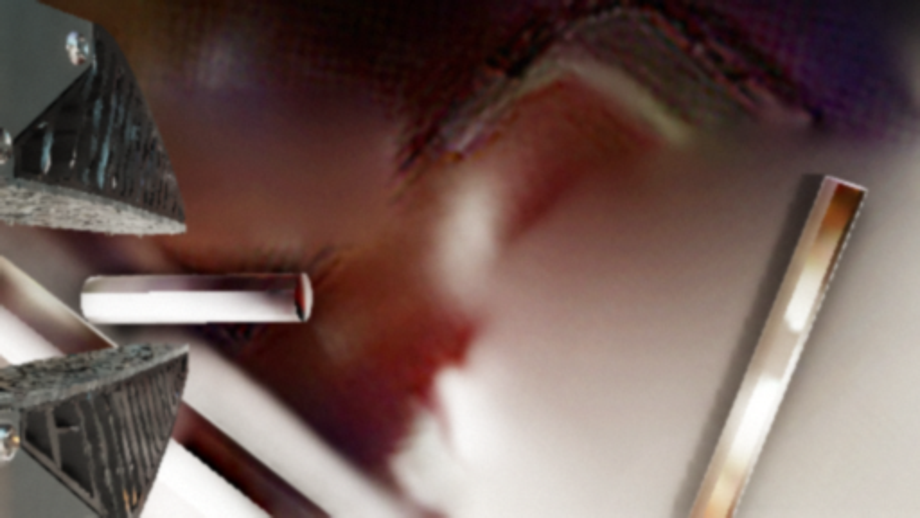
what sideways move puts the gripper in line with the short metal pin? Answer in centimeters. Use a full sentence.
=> In the left-right direction, the short metal pin is displaced from the claw by 0.3 centimetres right.
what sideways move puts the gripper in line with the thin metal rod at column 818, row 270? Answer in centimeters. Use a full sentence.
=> In the left-right direction, the thin metal rod is displaced from the claw by 12.2 centimetres right.
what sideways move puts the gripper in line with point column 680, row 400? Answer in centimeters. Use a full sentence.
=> In the left-right direction, point column 680, row 400 is displaced from the claw by 9.7 centimetres right.
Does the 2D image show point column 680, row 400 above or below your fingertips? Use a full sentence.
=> Point column 680, row 400 appears below the fingertips in the 2D image.
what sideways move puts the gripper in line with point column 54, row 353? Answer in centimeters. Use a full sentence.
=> In the left-right direction, point column 54, row 353 is displaced from the claw by 2.9 centimetres left.
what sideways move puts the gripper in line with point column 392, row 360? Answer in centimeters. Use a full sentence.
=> In the left-right direction, point column 392, row 360 is displaced from the claw by 3.8 centimetres right.
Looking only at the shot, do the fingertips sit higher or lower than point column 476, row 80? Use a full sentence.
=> The fingertips are lower in the shot.
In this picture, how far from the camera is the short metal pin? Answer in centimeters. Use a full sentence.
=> Along the camera's viewing axis, the short metal pin is 21.4 centimetres out.
